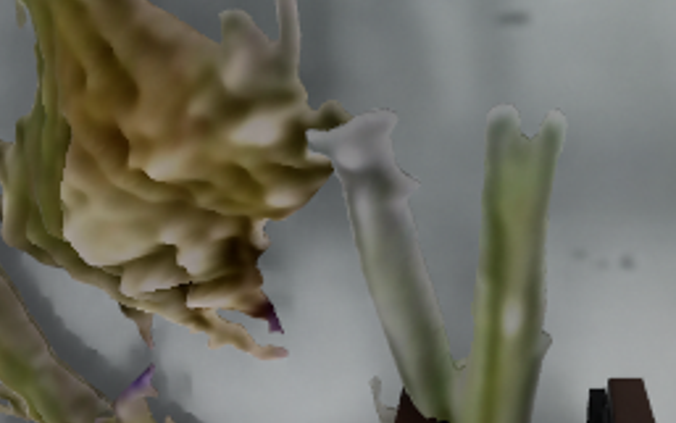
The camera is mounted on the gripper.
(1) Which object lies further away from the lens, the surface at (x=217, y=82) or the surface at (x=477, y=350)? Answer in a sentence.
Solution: In this photo, of the surface at (x=217, y=82) and the surface at (x=477, y=350), the more distant one is the surface at (x=217, y=82).
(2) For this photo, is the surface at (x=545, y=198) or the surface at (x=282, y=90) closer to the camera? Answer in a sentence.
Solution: From the camera's viewpoint, the closer of the surface at (x=545, y=198) and the surface at (x=282, y=90) is the surface at (x=545, y=198).
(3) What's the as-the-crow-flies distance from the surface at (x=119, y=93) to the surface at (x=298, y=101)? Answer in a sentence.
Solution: The vector from the surface at (x=119, y=93) to the surface at (x=298, y=101) has a length of 2.6 cm.
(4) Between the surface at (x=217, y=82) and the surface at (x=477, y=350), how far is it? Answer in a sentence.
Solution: The Euclidean distance from the surface at (x=477, y=350) to the surface at (x=217, y=82) measures 6.3 cm.
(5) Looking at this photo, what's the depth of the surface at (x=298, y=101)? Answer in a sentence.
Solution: In camera coordinates, the surface at (x=298, y=101) has a depth of 15.7 cm.
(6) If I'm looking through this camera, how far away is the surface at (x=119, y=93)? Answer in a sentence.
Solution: The z-distance from the camera to the surface at (x=119, y=93) is 15.1 cm.
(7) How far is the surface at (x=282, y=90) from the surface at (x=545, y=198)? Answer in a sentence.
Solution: distance from the surface at (x=282, y=90) to the surface at (x=545, y=198) is roughly 6.3 cm
